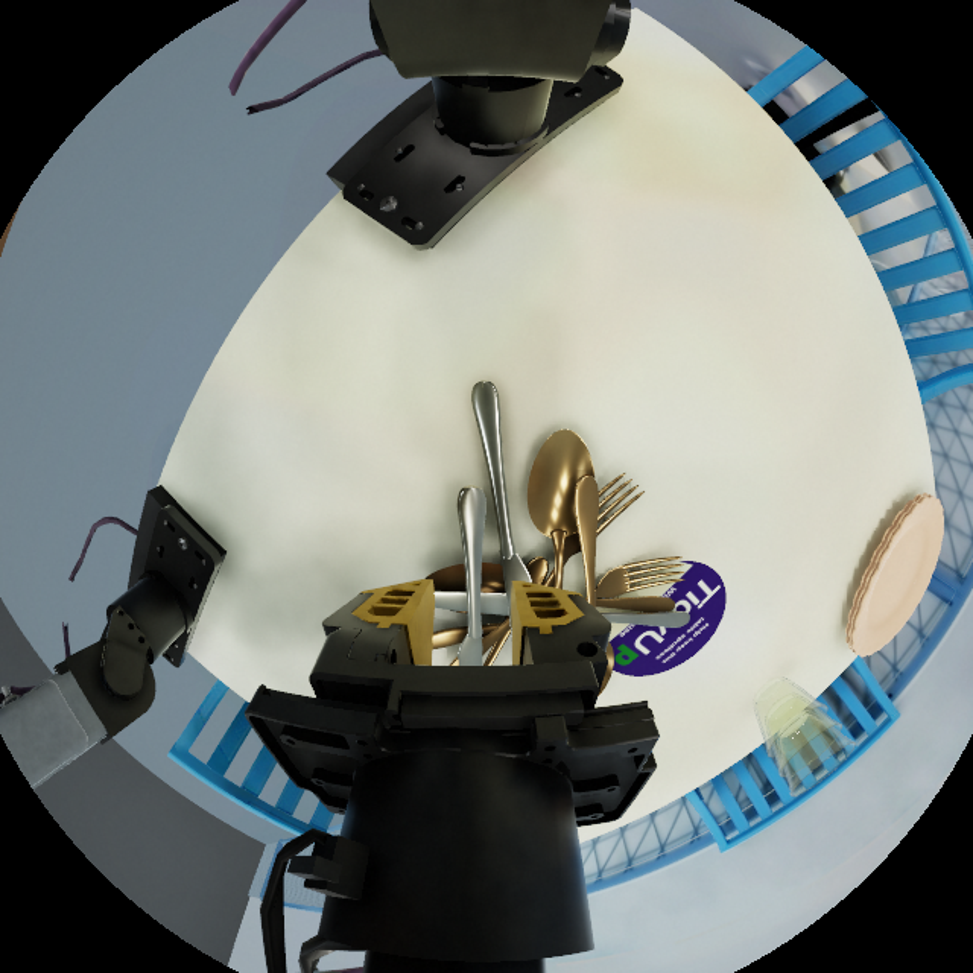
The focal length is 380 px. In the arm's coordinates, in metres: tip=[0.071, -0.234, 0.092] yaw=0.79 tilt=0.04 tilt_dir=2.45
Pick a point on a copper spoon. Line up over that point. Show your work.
Copper spoon: at (561, 473)
Spot straight below the gripper: (476, 539)
Offset right in the picture ~ 0.055 m
Offset up in the picture ~ 0.034 m
Picture right, in the arm's axes = (cos(yaw), sin(yaw)) = (cos(0.79), sin(0.79)) = (0.704, 0.710)
Picture up, in the arm's axes = (-sin(yaw), cos(yaw)) = (-0.710, 0.704)
Move = offset right * picture right + offset up * picture up = 0.055 * (0.704, 0.710) + 0.034 * (-0.710, 0.704) = (0.015, 0.063) m
New position = tip + move = (0.071, -0.234) + (0.015, 0.063) = (0.086, -0.171) m
Distance to move = sqrt(0.015**2 + 0.063**2) = 0.065 m
Lined up to begin with (within 0.02 m)? 0.065 >= 0.02, so no
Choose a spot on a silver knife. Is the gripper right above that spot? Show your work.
Silver knife: at (470, 646)
Spot straight below the gripper: (476, 539)
Offset right in the picture ~ -0.005 m
Offset up in the picture ~ -0.089 m
Picture right, in the arm's axes = (cos(yaw), sin(yaw)) = (cos(0.79), sin(0.79)) = (0.704, 0.710)
Picture up, in the arm's axes = (-sin(yaw), cos(yaw)) = (-0.710, 0.704)
Move = offset right * picture right + offset up * picture up = -0.005 * (0.704, 0.710) + (-0.089) * (-0.710, 0.704) = (0.060, -0.066) m
New position = tip + move = (0.071, -0.234) + (0.060, -0.066) = (0.131, -0.300) m
Distance to move = sqrt(0.060**2 + (-0.066)**2) = 0.089 m
Lined up (within 0.02 m)? 0.089 >= 0.02, so no
